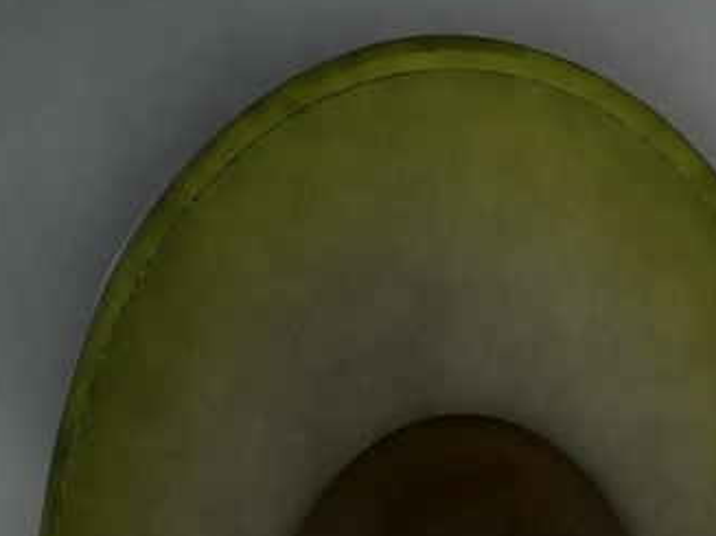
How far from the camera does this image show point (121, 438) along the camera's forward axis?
0.402 ft

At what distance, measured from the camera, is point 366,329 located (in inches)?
4.75

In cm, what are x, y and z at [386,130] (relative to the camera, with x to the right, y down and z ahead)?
(0.2, -1.0, 11.9)

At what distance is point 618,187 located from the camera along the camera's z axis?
11.9 cm

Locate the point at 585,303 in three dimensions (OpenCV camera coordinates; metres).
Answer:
(0.016, 0.002, 0.120)

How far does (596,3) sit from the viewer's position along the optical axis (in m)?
0.152

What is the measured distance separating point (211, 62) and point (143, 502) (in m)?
0.048

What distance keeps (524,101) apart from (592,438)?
2.5 centimetres

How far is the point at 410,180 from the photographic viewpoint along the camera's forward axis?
0.391 feet

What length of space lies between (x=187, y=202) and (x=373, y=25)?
0.130 feet

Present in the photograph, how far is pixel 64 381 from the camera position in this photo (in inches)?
6.30

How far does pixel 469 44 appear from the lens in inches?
4.69

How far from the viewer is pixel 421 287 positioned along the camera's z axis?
0.120m

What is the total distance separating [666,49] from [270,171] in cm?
4.9

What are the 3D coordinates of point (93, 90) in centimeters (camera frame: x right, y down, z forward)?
(-2.4, -1.6, 15.7)

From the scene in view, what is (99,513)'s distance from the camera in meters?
0.123
